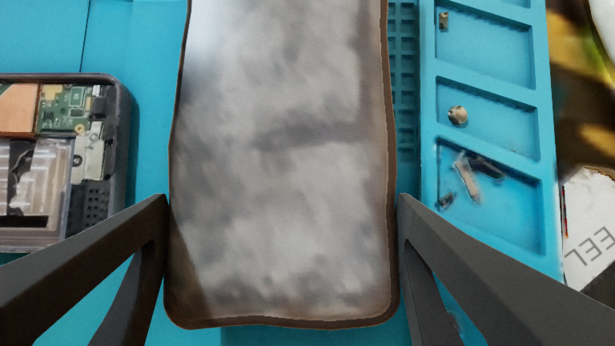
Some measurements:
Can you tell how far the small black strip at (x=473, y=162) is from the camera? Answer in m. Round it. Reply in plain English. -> In this image, the depth of the small black strip at (x=473, y=162) is roughly 0.15 meters.
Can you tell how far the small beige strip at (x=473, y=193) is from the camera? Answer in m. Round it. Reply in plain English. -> In this image, the depth of the small beige strip at (x=473, y=193) is roughly 0.15 meters.
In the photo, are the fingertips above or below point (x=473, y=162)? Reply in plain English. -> The fingertips appear below point (x=473, y=162) in the photo.
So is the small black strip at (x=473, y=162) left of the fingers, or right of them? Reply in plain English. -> To grasp the small black strip at (x=473, y=162), the jaws have to slide right.
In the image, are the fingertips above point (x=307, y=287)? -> Yes.
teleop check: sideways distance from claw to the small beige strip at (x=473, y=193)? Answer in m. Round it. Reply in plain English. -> Taken left-right from the claw, the small beige strip at (x=473, y=193) is located 0.07 meters right.
